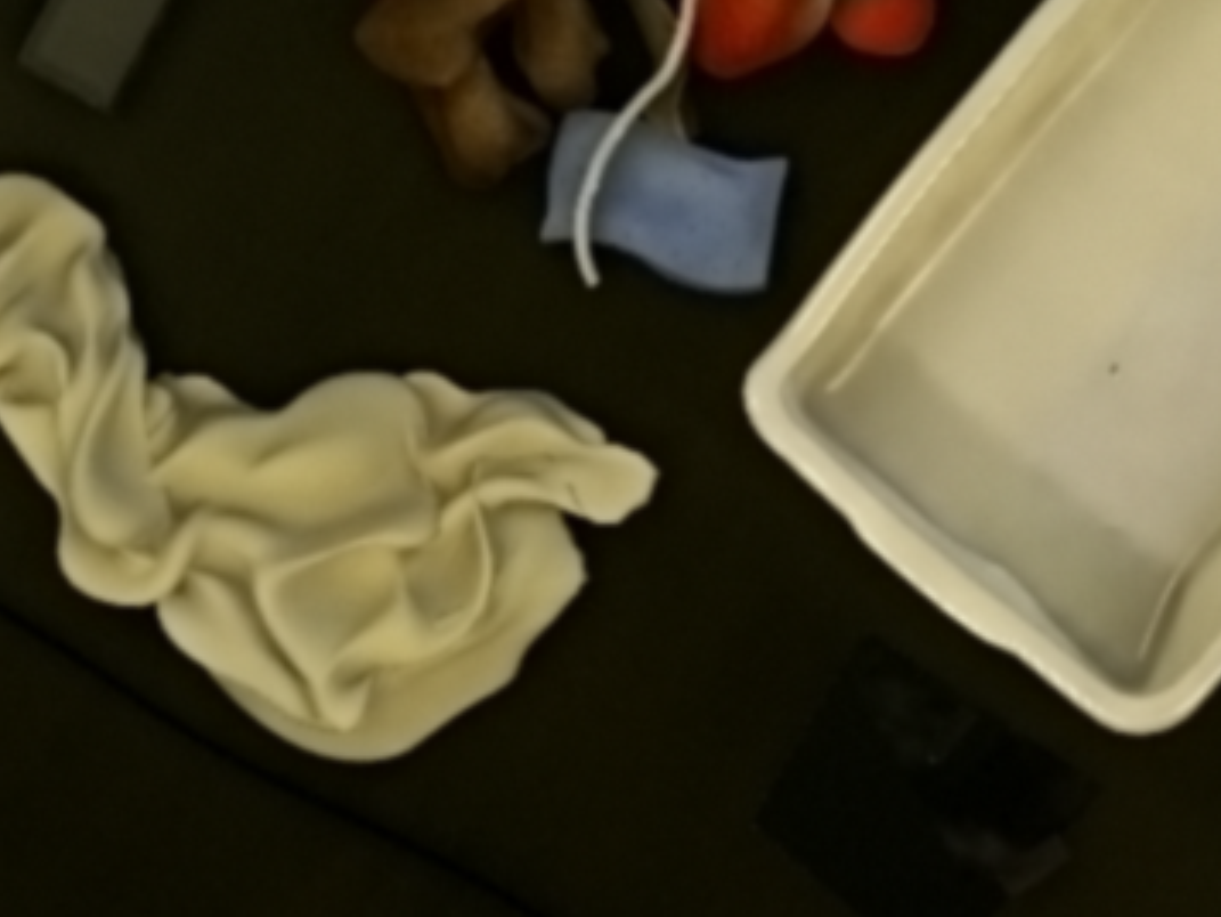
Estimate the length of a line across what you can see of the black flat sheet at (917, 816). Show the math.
Actual size ≈ 11.3 cm
Endpoints: (800, 738), (998, 870)
Apparent size = √((998 − 800)² + (870 − 738)²) = 238 px
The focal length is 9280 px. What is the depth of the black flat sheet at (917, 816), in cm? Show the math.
Distance = focal length × actual size / apparent size = 9280 × 11.3 / 238 = 440.6 cm
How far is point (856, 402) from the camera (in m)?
4.458
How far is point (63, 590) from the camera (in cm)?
443.7
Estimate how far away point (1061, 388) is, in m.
4.462
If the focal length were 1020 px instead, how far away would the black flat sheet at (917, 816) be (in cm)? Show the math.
Distance = focal length × actual size / apparent size = 1020 × 11.3 / 238 = 48.4 cm
